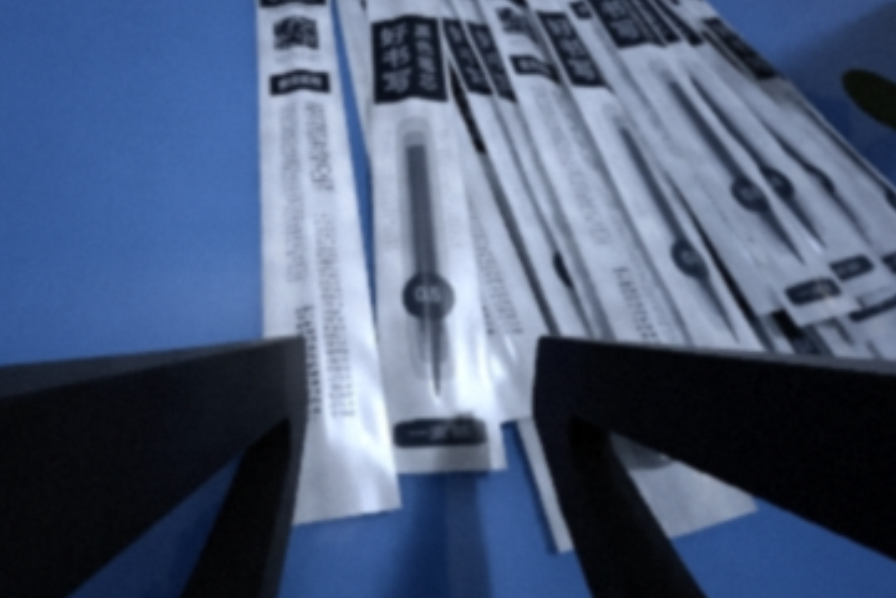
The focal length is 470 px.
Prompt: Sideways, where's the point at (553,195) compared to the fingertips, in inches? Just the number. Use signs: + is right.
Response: +1.6

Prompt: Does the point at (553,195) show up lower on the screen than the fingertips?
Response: nope

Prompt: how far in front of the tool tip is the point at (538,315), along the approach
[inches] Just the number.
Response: 1.4

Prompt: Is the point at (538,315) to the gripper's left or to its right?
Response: right

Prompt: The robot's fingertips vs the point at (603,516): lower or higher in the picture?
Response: higher

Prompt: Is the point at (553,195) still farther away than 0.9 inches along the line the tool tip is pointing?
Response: yep

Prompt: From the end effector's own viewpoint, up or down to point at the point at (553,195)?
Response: up

